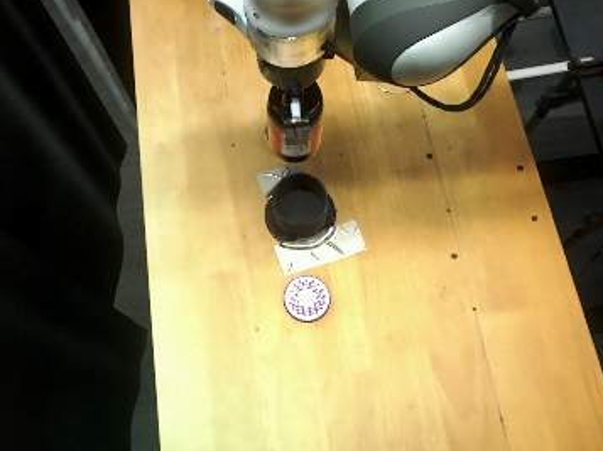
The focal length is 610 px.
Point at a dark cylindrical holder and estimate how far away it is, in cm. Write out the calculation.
Position in the image: (308, 211)
Edge pixels: (265, 223), (326, 192)
Span in pixels = √((326 − 265)² + (223 − 192)²) = 68 px
Physical span ≈ 10.5 cm
Distance = focal length × physical span ÷ span in pixels = 610 × 10.5 ÷ 68 = 94.2 cm
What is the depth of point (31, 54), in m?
1.267
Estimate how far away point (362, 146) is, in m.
0.940
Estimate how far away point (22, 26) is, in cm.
123.4
